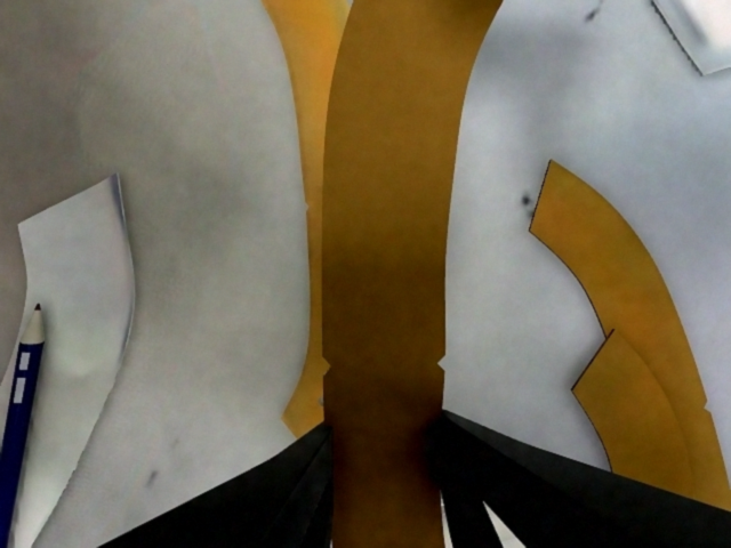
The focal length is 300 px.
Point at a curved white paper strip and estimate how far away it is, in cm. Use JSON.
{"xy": [74, 391], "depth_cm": 14.1}
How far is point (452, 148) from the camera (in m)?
0.069
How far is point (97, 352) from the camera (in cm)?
13.8
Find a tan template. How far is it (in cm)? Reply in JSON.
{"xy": [609, 248], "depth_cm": 11.8}
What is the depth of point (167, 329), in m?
0.136
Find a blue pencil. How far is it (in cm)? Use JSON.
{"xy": [10, 469], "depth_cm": 13.9}
